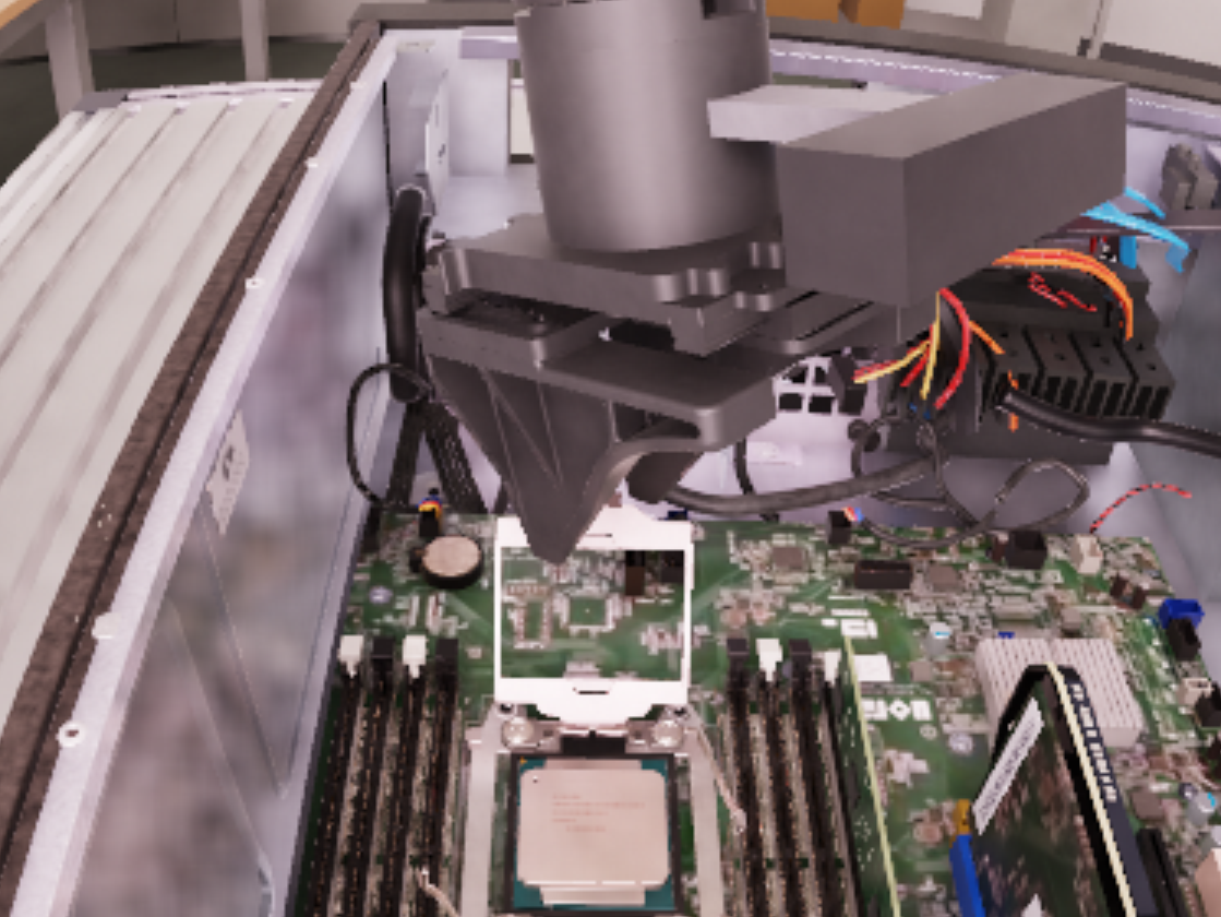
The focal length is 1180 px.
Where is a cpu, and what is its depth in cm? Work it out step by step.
Pixel: (581, 862)
Endpoints: (517, 835), (671, 835)
Size in pixels = 671 - 517 = 154 px
Actual size ≈ 4.5 cm
Depth = focal length * actual size / size in pixels = 1180 * 4.5 / 154 = 34.5 cm
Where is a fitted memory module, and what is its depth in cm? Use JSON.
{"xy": [846, 699], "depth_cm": 36.1}
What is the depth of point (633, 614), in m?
0.41
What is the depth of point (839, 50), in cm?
41.9
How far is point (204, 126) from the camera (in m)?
0.72
